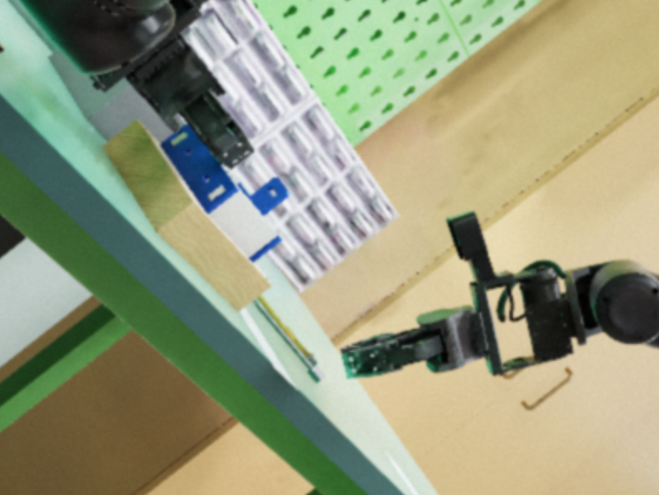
Calculate the distance from the point at (317, 30) to the rod at (294, 347). 0.83 m
Between the point at (117, 246) and the block at (123, 150), how far is it? 0.17 m
Could you work out the distance between the point at (243, 384) and the point at (485, 279)? 0.28 m
Please tell me the depth of the block at (123, 150) as seen from the camera. 1.05 m
What's the distance to the point at (117, 246) from the camera position? 0.91 m
ok so the point at (301, 218) and the rod at (294, 347), which one is further away from the camera in this shot The point at (301, 218)
